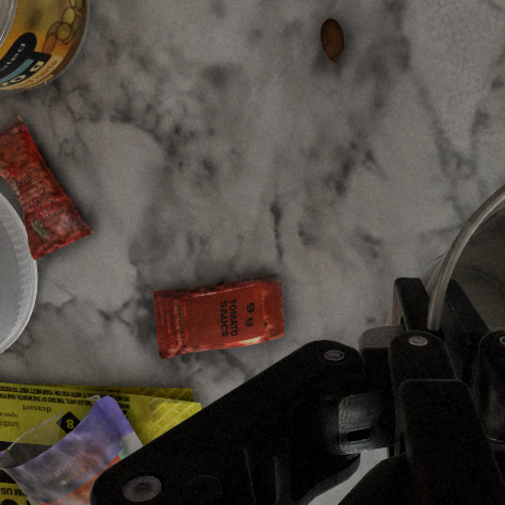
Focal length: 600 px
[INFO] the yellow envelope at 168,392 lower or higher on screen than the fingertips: Lower.
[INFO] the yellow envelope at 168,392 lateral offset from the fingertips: 110 mm to the left.
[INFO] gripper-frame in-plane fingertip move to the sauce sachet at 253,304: 61 mm to the left, then 53 mm down.
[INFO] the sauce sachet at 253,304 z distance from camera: 303 mm.
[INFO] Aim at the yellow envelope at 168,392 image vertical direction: Down.
